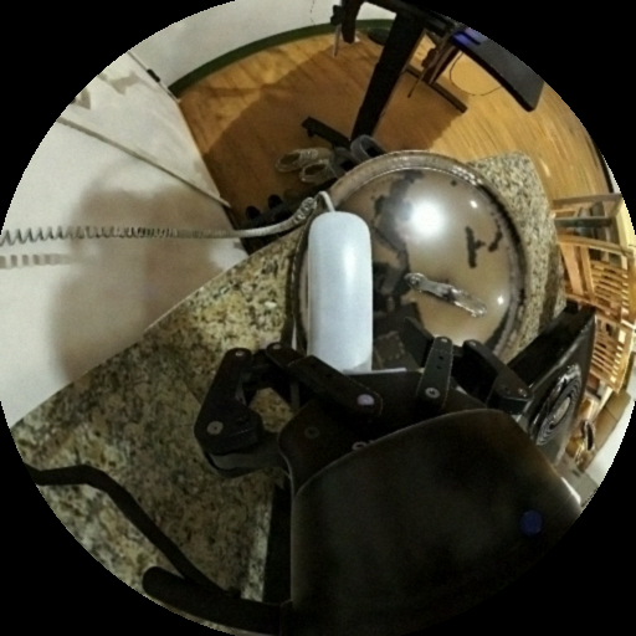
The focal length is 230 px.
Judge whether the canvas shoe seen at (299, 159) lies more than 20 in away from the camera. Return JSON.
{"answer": true}
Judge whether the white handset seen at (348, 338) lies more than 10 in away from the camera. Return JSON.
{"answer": false}
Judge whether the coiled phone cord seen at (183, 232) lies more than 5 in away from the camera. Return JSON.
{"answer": true}
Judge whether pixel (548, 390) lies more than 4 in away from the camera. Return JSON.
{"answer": true}
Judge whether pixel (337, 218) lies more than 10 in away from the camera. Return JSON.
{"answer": false}
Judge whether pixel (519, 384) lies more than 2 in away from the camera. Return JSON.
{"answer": true}
